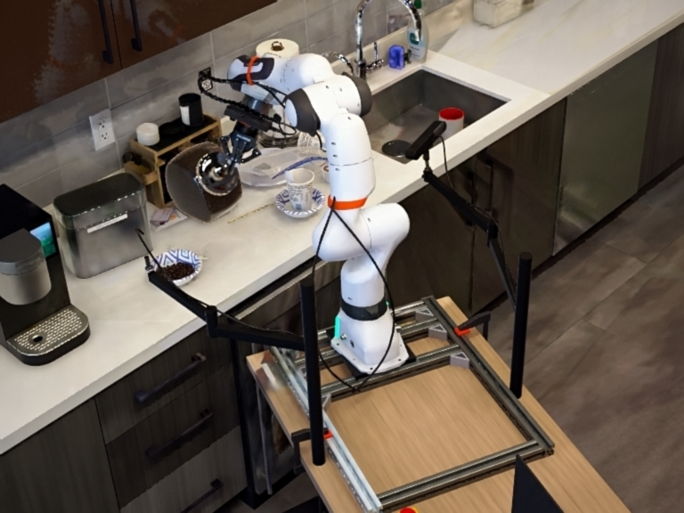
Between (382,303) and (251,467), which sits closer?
(382,303)

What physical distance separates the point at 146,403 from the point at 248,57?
3.177ft

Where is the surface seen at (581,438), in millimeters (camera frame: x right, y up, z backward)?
(801, -610, -3810)

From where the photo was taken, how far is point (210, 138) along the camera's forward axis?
3558 millimetres

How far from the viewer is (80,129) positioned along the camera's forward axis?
328.9 centimetres

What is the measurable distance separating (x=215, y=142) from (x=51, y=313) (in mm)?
834

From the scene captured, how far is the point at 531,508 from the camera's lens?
2.395 meters

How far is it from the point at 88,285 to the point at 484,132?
1.409 meters

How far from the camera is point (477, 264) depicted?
4.057 metres

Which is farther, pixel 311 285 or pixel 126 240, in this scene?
pixel 126 240

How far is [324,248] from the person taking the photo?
9.077ft

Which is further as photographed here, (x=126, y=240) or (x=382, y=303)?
(x=126, y=240)

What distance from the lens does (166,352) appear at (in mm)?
3018

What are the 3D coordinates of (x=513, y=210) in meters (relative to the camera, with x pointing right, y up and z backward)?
(0.617, 0.165, -4.093)

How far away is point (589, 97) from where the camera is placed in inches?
163.39

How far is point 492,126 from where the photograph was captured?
3.795 meters

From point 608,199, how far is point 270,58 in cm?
213.0
